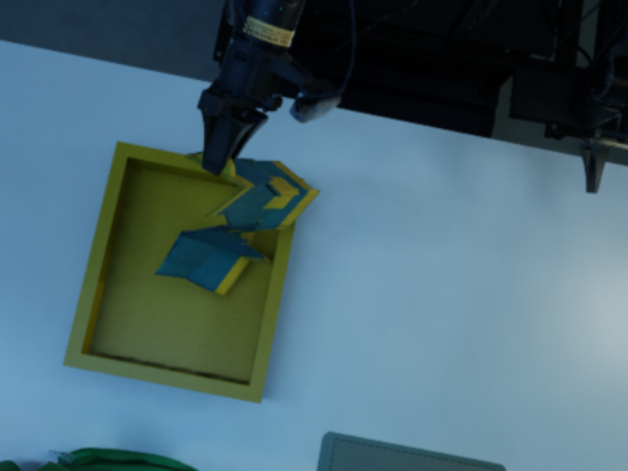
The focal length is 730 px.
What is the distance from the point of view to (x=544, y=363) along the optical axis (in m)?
1.214

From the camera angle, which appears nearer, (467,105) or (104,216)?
(104,216)

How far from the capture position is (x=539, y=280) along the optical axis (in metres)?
1.237

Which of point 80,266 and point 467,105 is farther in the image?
point 467,105

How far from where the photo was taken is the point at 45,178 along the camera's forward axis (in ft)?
3.875

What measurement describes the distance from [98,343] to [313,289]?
13.86 inches

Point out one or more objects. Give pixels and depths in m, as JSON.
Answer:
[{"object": "shorts", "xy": [263, 190], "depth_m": 0.873}]

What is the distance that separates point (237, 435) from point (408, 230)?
433 millimetres

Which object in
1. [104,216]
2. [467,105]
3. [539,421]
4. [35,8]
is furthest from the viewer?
[35,8]

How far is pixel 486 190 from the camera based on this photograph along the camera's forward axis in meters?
1.255

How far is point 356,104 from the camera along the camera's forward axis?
6.035ft

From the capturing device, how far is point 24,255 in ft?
3.794

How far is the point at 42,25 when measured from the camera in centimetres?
199.3

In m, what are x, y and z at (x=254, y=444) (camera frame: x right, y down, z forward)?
(-0.093, 0.327, 1.144)

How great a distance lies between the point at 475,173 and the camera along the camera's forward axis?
125.8 cm

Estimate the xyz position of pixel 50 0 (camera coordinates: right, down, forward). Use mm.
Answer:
(-734, -654, 2007)

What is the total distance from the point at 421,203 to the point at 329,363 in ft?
1.014

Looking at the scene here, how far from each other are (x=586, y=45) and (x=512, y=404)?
4.406ft
